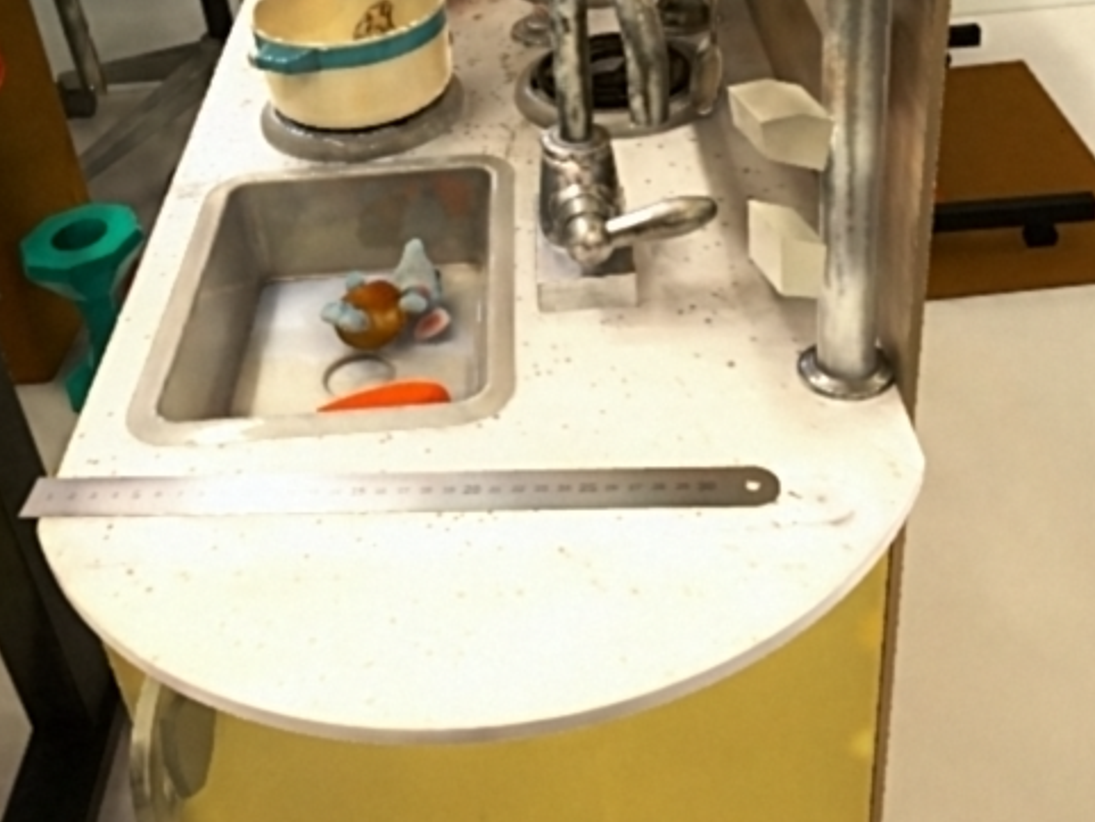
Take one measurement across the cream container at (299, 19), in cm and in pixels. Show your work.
True span ≈ 12.3 cm
Opposite edges: (255, 63), (448, 31)
Apparent span = √((448 - 255)² + (63 - 31)²) = 196 px
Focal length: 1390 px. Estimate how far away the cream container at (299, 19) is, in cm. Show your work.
Depth = focal length · true span / apparent span = 1390 · 12.3 / 196 = 87.2 cm
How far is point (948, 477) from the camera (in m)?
1.38
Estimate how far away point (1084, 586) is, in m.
1.25
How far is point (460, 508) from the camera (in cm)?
58.7
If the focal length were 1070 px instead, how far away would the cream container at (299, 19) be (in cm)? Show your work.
Depth = focal length · true span / apparent span = 1070 · 12.3 / 196 = 67.1 cm
